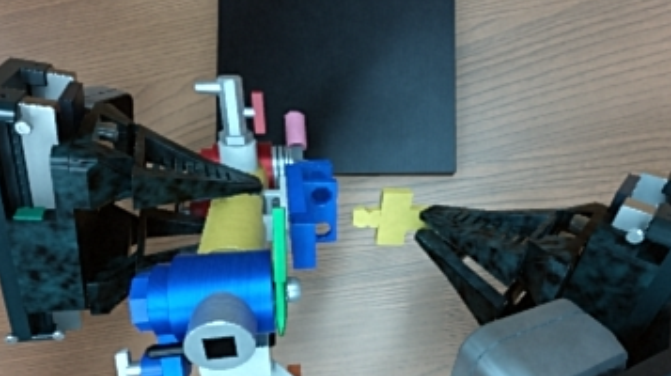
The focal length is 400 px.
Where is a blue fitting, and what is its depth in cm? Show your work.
Pixel: (145, 286)
Opposite edges: (148, 270), (154, 334)
Span in the image = √((154 - 148)² + (334 - 270)²) = 64 px
Physical span ≈ 2.3 cm
Depth = focal length · physical span / span in the image = 400 · 2.3 / 64 = 14.4 cm
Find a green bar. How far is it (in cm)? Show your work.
Pixel: (282, 294)
Opposite edges: (278, 207), (282, 336)
Span in the image = √((282 - 278)² + (336 - 207)²) = 129 px
Physical span ≈ 4.7 cm
Depth = focal length · physical span / span in the image = 400 · 4.7 / 129 = 14.6 cm
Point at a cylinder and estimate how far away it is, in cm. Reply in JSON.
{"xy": [205, 320], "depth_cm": 12.5}
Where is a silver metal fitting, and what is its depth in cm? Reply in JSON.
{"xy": [230, 100], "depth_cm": 19.7}
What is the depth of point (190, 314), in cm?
13.5
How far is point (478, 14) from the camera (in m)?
0.344
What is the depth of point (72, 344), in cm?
35.1
